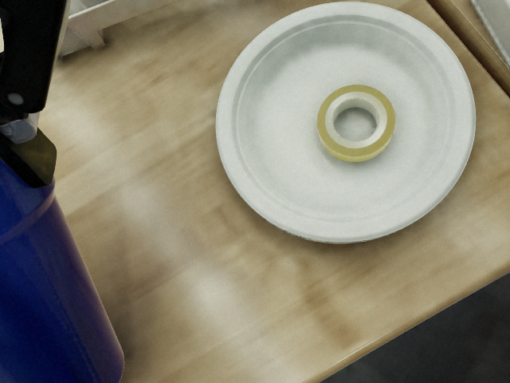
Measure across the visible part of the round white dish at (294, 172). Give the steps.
Physical span ≈ 15.3 cm
Opposite edges: (255, 211), (435, 32)
Apparent span = sqrt((435 - 255)^2 + (211 - 32)^2) = 254 px
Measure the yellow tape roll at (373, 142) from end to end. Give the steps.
Physical span ≈ 4.5 cm
Opposite edges: (317, 123), (395, 123)
Apparent span = 395 - 317 = 78 px
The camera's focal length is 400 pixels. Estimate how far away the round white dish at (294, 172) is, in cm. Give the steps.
Distance = focal length * physical span / apparent span = 400 * 15.3 / 254 = 24.1 cm
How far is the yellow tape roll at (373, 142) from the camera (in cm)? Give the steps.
Distance = focal length * physical span / apparent span = 400 * 4.5 / 78 = 23.1 cm
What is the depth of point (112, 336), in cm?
23.3
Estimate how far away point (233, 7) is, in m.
0.301
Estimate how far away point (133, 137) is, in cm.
29.5
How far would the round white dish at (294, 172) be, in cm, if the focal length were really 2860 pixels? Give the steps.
Distance = focal length * physical span / apparent span = 2860 * 15.3 / 254 = 172.3 cm
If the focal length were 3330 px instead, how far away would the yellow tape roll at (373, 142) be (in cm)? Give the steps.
Distance = focal length * physical span / apparent span = 3330 * 4.5 / 78 = 192.1 cm
